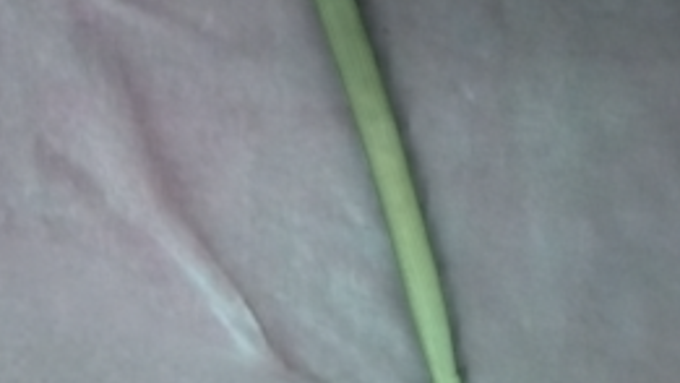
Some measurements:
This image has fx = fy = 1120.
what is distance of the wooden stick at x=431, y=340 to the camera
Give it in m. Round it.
I'd say 0.48m.
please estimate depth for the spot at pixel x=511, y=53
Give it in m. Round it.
Roughly 0.47m.
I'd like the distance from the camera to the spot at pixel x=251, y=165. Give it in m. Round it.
About 0.47m.
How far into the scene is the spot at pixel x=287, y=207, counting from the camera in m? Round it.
Roughly 0.47m.
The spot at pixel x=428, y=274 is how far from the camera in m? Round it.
It's about 0.47m away.
